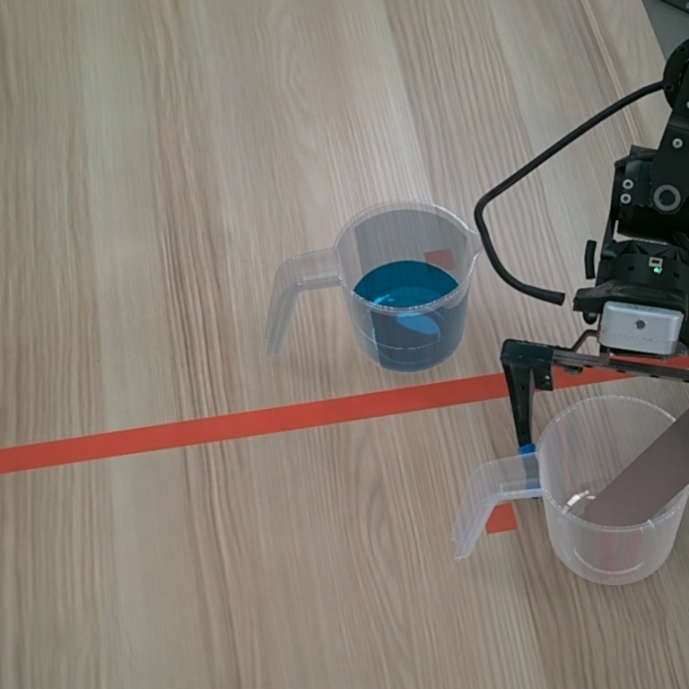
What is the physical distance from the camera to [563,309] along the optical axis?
116.3 centimetres

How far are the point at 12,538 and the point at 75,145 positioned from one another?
13.77 inches

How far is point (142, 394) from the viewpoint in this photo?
1.143m

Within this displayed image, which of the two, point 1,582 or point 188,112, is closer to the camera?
point 1,582

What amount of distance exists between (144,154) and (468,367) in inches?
12.52

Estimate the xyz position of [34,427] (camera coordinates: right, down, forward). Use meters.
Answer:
(-0.206, 0.055, 1.132)

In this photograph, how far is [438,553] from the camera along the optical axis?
3.447 ft

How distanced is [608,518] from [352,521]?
0.160 metres

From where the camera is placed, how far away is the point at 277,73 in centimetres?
133.0

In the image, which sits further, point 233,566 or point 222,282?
point 222,282

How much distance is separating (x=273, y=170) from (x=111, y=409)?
238 mm

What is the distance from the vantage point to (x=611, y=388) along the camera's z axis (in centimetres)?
111.9

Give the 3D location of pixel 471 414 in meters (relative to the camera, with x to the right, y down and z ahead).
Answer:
(0.083, 0.046, 1.114)

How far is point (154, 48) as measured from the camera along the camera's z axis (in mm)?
1357

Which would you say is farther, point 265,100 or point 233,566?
point 265,100

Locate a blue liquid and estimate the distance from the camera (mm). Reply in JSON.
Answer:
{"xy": [391, 284], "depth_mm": 1141}

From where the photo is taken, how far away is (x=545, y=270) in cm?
118.6

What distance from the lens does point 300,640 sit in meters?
1.020

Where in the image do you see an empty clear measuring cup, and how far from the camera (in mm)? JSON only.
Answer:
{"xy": [606, 424], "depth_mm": 1022}
